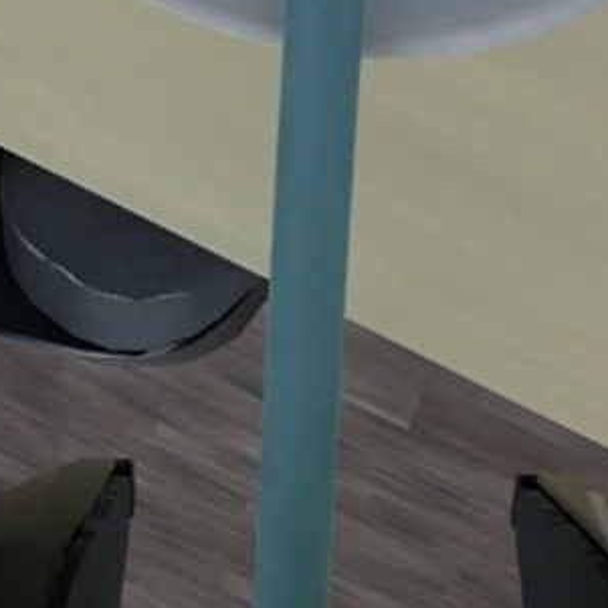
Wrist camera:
How far are the teal bent straw near (291,508) and the spot at (279,196) from each other? Answer: 2.9cm
If I drew a straight line from the spot at (340,25) to the spot at (79,556), how long would it be? Answer: 5.6cm
Work out how far the spot at (340,25) is from the camera's viewpoint. Answer: 11.0cm
Tell me which of the spot at (279,196) and the spot at (95,326) sits nearer to the lens. Answer: The spot at (279,196)
